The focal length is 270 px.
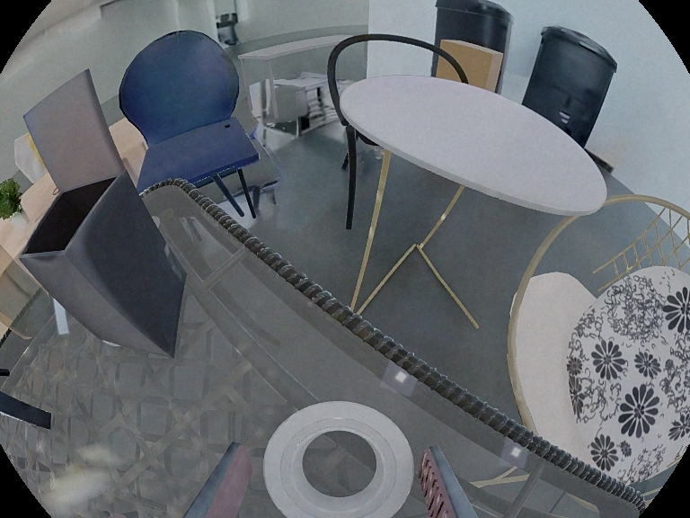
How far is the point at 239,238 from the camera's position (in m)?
0.205

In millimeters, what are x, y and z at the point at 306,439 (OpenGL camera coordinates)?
(-17, -81, -101)

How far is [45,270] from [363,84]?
54.0 cm

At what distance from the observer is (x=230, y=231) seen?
212mm

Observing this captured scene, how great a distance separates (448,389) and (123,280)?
193 millimetres

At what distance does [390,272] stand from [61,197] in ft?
3.060

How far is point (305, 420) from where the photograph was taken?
107 millimetres

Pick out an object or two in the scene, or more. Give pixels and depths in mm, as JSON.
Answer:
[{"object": "round white table", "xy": [412, 110], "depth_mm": 360}, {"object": "white tape roll", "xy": [280, 457], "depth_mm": 95}, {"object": "gold wire chair", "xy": [511, 366], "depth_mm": 332}, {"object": "blue chair", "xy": [190, 96], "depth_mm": 702}, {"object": "dark grey open box", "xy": [136, 271], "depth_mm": 121}]

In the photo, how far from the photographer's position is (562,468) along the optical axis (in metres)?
0.095

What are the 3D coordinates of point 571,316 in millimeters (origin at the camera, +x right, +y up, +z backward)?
(443, -111, -387)

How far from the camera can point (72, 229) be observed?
0.399 ft

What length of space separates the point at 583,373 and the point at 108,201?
606 millimetres

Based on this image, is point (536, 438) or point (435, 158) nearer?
point (536, 438)

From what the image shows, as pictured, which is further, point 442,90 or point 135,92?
point 135,92

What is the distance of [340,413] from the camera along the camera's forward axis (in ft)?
0.357

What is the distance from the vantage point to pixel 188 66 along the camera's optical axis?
0.621 metres

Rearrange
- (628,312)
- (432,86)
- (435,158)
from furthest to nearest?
(432,86), (628,312), (435,158)

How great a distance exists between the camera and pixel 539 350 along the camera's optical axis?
13.98 inches
